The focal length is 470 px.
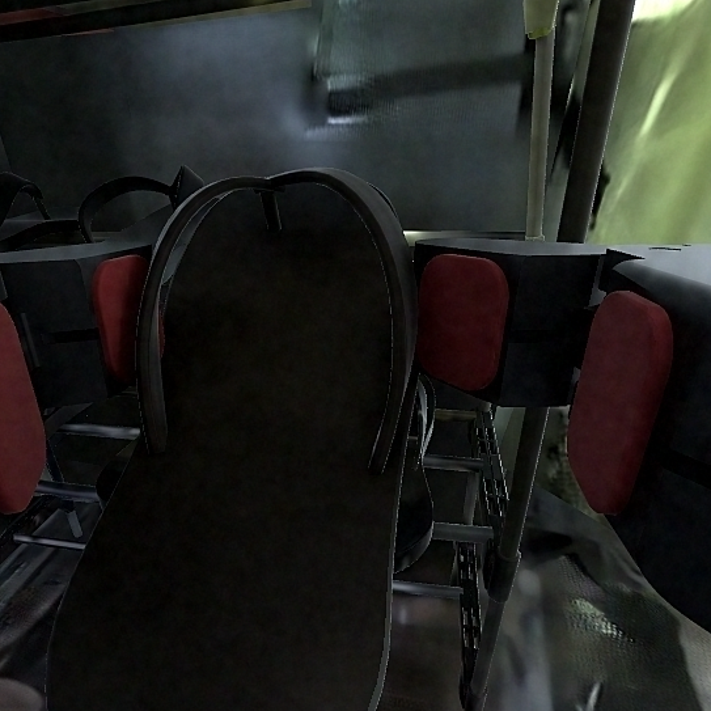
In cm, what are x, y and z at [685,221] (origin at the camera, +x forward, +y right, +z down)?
(46.2, 28.4, -11.1)

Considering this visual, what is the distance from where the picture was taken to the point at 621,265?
0.09 m

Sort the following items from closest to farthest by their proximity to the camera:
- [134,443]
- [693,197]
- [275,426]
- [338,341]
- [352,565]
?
[352,565] < [275,426] < [338,341] < [134,443] < [693,197]

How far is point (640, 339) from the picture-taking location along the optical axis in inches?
2.83

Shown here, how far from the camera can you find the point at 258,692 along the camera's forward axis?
0.09 meters

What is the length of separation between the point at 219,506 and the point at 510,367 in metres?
0.08

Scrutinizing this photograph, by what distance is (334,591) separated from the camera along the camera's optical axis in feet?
0.34

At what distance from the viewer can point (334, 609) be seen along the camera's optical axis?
3.93 inches

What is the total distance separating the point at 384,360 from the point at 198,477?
7.0cm

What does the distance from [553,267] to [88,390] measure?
121 millimetres

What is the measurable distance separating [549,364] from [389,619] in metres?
0.07

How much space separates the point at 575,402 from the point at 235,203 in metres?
0.18

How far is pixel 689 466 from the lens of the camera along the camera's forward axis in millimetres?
67

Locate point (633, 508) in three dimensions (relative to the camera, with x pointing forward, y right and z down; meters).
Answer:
(0.073, 0.041, 0.023)

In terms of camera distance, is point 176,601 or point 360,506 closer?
point 176,601

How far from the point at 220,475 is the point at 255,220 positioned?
0.424 ft

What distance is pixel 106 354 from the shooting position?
12.3cm

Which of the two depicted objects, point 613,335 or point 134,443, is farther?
point 134,443

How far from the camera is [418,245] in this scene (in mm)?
145

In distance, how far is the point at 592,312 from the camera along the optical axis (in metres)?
0.12

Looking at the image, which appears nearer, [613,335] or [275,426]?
[613,335]

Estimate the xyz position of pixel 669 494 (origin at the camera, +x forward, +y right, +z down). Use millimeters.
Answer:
(66, 41, 19)

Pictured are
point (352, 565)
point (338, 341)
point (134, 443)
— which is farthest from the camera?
point (134, 443)
